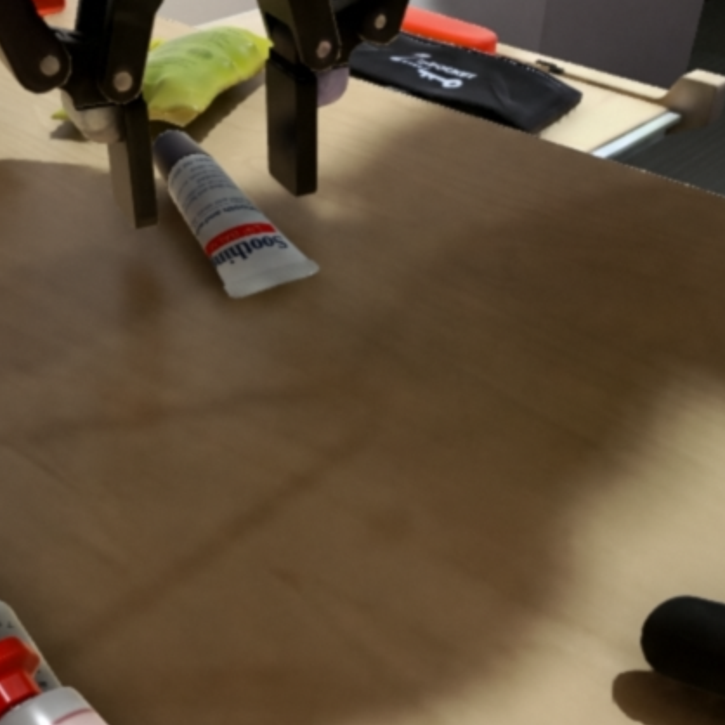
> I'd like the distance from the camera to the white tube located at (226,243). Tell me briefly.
Maybe 273mm.
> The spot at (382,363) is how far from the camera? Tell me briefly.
Roughly 242mm from the viewpoint.
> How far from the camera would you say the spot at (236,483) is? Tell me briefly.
Roughly 202mm from the viewpoint.
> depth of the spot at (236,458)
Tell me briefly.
The depth is 209mm.
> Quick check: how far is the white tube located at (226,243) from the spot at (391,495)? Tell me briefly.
approx 105mm
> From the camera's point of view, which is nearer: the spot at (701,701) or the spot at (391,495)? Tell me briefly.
The closer one is the spot at (701,701).
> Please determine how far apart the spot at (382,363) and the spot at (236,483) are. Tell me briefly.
The distance is about 57mm.
